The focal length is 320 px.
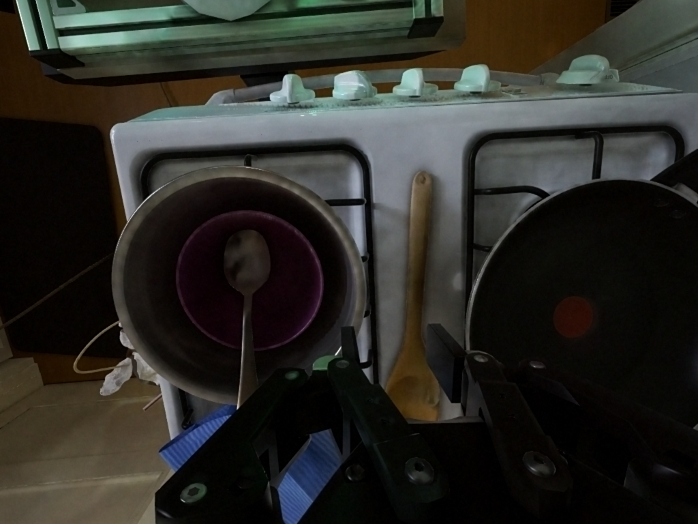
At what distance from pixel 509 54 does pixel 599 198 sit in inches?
45.94

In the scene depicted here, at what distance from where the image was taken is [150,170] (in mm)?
328

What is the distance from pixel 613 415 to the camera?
0.305 feet

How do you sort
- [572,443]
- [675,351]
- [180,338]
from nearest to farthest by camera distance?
[572,443]
[180,338]
[675,351]

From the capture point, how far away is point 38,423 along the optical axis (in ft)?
3.563

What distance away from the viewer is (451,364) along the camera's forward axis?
134mm

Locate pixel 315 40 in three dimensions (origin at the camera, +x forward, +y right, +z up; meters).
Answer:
(0.419, -0.044, 0.289)

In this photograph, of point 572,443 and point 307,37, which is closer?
point 572,443

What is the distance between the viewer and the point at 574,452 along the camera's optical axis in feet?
0.347

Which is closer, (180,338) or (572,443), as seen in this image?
(572,443)

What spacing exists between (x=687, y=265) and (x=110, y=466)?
4.097 ft

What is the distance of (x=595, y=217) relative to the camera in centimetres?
31.8

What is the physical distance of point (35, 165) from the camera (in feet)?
3.820

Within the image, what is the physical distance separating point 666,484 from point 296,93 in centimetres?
37.9

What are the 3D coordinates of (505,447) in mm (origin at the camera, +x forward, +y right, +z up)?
(73, 36, -42)

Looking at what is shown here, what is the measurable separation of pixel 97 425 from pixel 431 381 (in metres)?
1.212

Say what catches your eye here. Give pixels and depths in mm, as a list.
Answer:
- metal spoon (244, 254): 298 mm
- stove grate (639, 129): 331 mm
- knob (600, 70): 351 mm
- wooden utensil (418, 386): 373 mm

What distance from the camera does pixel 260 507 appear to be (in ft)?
0.219
